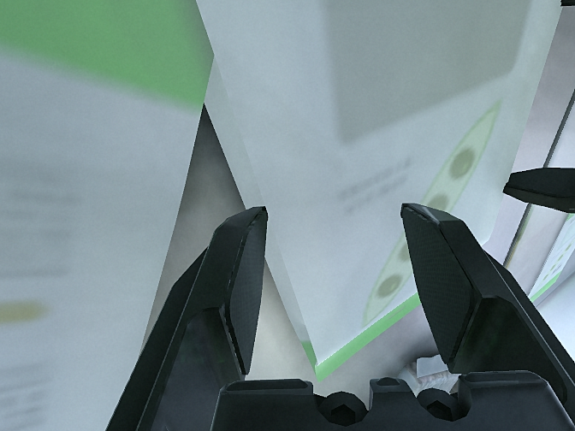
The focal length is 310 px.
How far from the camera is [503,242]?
0.296 m

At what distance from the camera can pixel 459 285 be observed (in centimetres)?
6.2

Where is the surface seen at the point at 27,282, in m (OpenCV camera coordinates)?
(-0.053, 0.014, 0.074)

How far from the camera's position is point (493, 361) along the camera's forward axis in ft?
0.195

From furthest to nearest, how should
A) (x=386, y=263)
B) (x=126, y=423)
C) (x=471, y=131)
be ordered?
(x=386, y=263) → (x=471, y=131) → (x=126, y=423)

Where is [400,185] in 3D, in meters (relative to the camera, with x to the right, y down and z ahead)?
(0.043, -0.011, 0.110)

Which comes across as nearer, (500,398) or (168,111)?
(500,398)

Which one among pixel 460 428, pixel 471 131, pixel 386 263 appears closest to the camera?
pixel 460 428

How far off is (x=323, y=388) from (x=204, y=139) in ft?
0.764

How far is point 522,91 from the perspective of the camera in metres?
0.116

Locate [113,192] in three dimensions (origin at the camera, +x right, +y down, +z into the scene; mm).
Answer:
(-36, -5, 72)

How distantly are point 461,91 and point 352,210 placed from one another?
0.057 m

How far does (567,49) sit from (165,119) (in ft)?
0.824

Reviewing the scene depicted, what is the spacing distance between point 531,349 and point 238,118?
0.241 feet

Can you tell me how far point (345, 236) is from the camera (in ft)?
0.361

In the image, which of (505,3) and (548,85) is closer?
(505,3)

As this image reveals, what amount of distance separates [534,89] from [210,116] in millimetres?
136

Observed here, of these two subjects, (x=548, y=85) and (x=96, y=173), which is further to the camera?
(x=548, y=85)

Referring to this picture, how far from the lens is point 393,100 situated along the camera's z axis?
0.088m

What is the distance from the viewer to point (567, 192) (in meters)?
0.136

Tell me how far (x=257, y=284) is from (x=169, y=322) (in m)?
0.028

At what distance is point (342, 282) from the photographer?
0.125 m

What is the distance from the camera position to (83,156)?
0.219 ft
